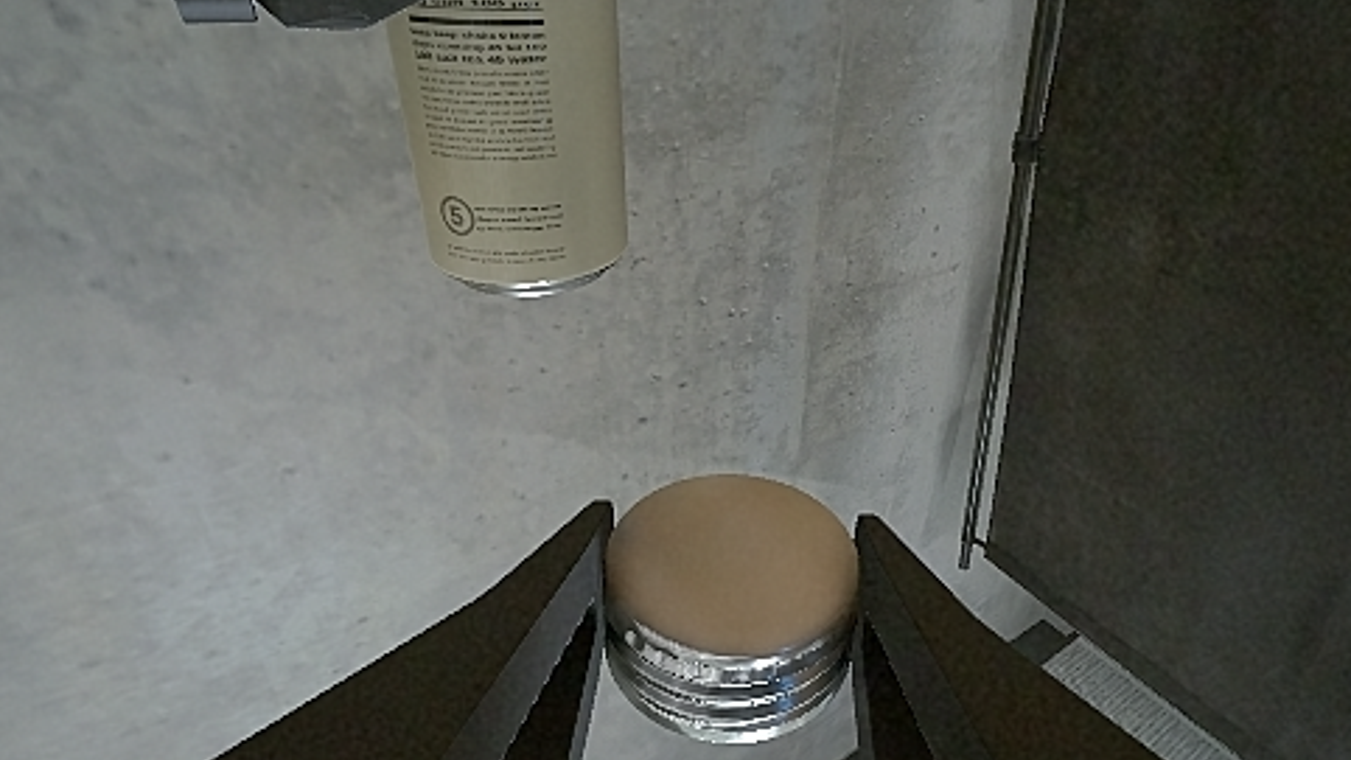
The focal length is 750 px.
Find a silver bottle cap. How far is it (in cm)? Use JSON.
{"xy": [713, 565], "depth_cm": 10.6}
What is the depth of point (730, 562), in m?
0.107
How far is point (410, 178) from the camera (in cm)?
56.3
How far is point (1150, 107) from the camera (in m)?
0.702
